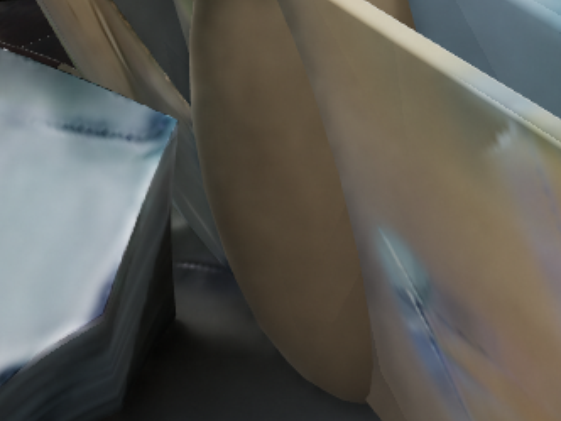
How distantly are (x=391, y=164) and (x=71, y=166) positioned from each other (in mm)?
68

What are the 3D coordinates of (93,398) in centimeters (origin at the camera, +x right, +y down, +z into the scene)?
(-5.1, 5.1, 27.6)

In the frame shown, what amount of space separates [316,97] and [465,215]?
47 millimetres

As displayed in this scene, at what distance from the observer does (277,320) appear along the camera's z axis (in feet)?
0.83

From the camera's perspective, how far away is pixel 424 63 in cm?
15.5

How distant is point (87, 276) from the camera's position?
198 millimetres

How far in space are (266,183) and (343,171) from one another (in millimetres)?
19

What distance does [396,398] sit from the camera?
25.3 cm

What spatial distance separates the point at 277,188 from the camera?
0.22 m

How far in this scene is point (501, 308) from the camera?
0.568ft

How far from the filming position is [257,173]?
0.714 ft

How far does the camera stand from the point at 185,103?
249 millimetres

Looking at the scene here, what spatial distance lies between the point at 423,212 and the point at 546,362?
3.3cm

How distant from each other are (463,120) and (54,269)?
9.1 centimetres

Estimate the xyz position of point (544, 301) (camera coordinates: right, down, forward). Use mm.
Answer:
(40, 14, 158)

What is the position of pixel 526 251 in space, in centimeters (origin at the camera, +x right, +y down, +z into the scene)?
(3.7, 0.6, 15.6)

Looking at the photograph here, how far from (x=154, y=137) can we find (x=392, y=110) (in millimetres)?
54

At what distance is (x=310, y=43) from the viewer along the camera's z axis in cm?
19.1
